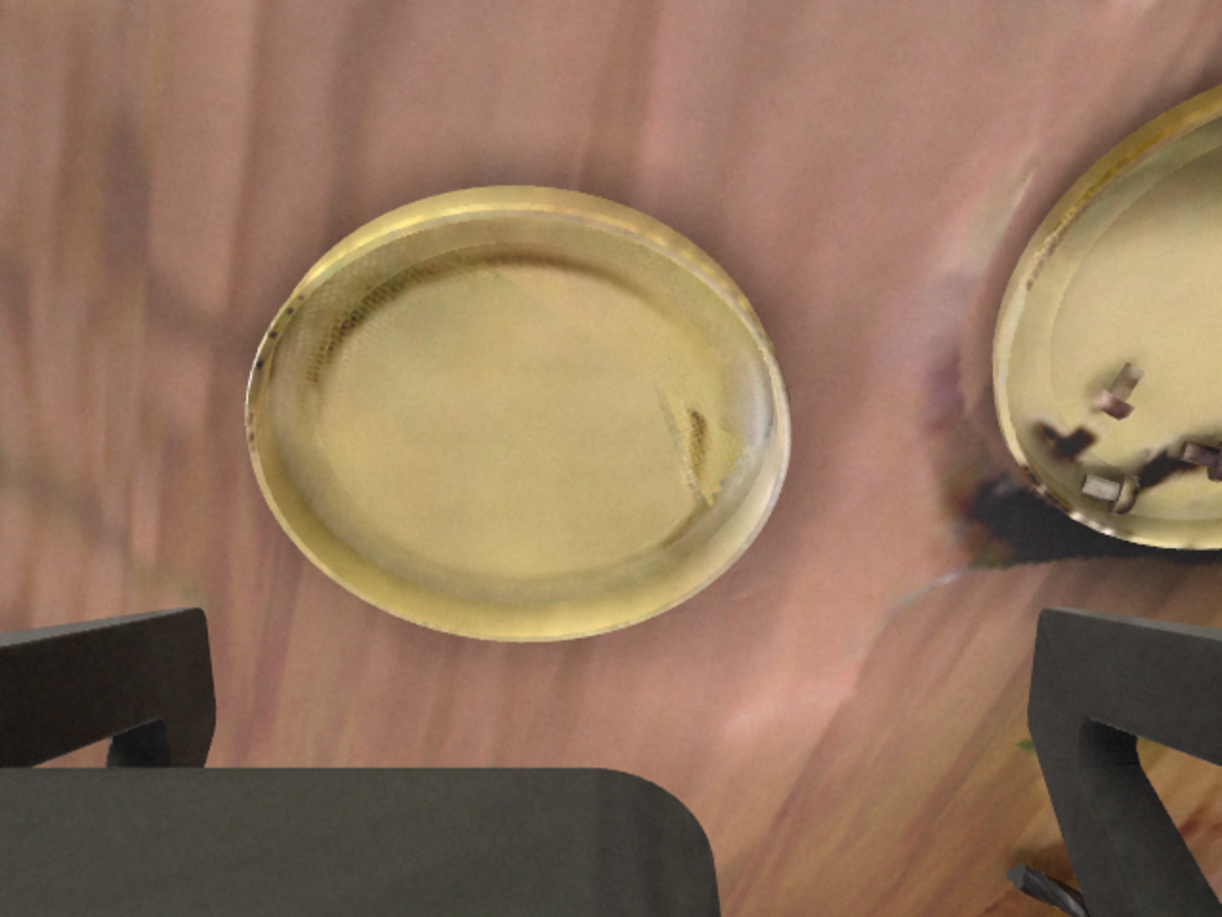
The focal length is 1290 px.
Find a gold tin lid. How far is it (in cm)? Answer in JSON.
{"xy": [432, 436], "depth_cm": 17.2}
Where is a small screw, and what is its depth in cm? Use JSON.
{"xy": [1116, 493], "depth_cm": 17.6}
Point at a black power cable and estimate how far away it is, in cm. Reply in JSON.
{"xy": [1060, 900], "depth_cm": 23.6}
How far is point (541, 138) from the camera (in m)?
0.149
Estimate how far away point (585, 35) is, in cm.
14.2
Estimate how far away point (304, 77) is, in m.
0.144
